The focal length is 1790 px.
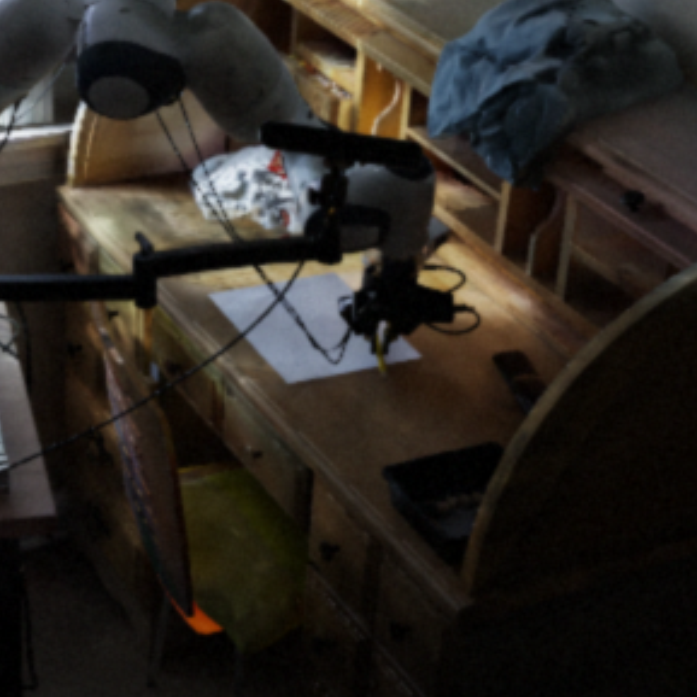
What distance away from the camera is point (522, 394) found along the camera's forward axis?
2461 millimetres

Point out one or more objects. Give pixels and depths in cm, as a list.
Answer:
- drawer (346,640): 236.2 cm
- wooden chair (148,432): 240.5 cm
- blue cloth (519,97): 226.1 cm

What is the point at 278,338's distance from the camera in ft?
8.49

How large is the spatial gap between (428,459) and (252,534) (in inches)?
17.60

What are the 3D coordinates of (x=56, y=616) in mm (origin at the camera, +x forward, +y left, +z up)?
(3220, 531, -487)

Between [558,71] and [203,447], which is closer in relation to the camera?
[558,71]

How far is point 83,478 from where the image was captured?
3.19 metres

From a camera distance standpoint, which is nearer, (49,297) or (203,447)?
(49,297)

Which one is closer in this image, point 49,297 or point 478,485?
point 49,297

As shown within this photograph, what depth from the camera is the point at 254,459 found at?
2502mm

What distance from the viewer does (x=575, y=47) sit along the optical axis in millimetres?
2326

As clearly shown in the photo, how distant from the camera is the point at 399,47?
259.0 centimetres

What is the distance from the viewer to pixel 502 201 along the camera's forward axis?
2.49 metres

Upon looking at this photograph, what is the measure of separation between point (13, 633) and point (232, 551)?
1.117 ft

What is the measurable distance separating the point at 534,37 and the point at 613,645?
2.608 ft

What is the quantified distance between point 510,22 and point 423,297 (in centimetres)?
38.3

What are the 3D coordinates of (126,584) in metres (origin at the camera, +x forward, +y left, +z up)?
(3.114, 0.390, -0.415)

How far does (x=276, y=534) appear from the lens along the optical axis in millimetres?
2603
